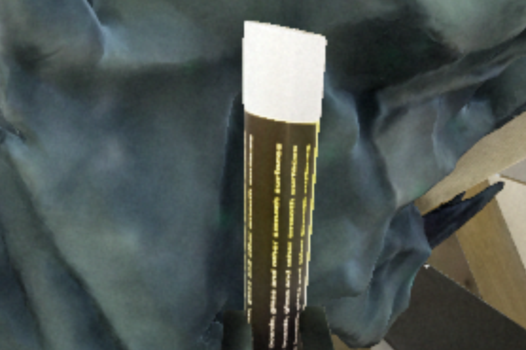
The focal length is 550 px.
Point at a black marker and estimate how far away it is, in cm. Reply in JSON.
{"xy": [282, 118], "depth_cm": 10.6}
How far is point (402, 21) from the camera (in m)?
0.123
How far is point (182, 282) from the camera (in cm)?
15.5
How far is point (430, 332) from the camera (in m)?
0.407
